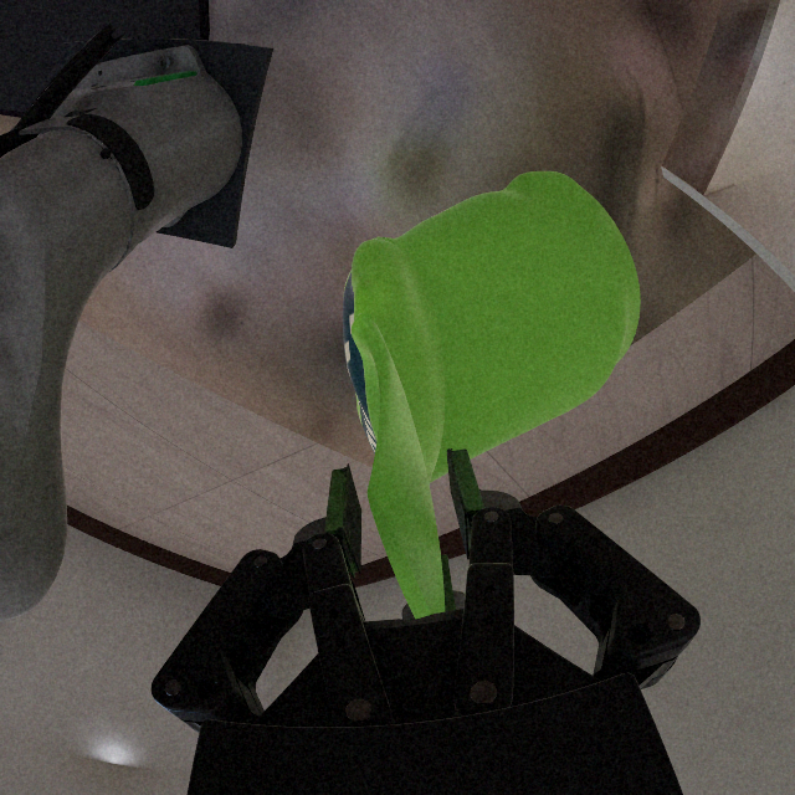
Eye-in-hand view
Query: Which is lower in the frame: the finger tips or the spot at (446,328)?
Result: The finger tips
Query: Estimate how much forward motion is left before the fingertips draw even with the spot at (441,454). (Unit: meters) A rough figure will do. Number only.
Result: 0.12
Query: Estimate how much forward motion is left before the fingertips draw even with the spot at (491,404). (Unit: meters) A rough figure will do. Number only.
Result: 0.12
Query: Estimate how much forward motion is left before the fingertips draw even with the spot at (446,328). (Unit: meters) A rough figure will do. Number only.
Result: 0.10
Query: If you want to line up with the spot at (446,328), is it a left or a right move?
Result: right
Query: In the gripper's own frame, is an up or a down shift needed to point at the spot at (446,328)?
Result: up
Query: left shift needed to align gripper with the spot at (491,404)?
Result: No
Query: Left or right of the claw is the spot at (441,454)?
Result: right
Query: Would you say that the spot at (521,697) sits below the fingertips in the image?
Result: Yes
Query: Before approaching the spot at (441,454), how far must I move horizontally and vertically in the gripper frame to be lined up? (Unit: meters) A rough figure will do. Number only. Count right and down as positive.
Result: 0.04, 0.07
